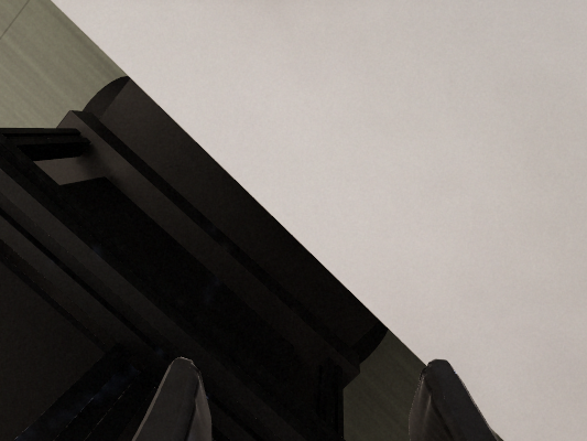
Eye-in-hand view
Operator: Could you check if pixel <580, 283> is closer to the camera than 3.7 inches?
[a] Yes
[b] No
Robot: [b]
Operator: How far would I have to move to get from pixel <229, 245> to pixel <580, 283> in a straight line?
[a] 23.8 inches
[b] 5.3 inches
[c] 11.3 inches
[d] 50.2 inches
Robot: [a]
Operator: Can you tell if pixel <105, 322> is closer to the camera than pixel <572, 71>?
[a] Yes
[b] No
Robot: [b]
